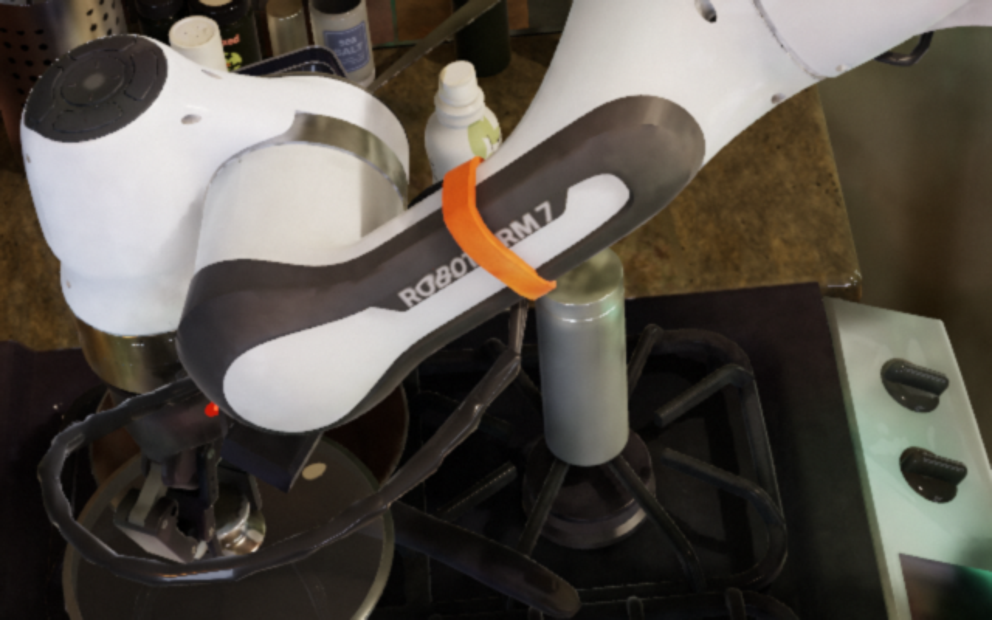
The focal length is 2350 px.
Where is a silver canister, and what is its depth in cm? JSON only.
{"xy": [578, 394], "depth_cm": 144.0}
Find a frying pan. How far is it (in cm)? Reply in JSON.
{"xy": [490, 554], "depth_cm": 138.0}
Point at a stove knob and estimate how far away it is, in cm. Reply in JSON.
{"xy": [905, 388], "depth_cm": 160.5}
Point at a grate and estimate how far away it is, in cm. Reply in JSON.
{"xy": [729, 355], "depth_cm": 158.2}
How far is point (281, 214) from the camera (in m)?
1.051
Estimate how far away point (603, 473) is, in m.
1.521
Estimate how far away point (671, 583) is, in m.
1.457
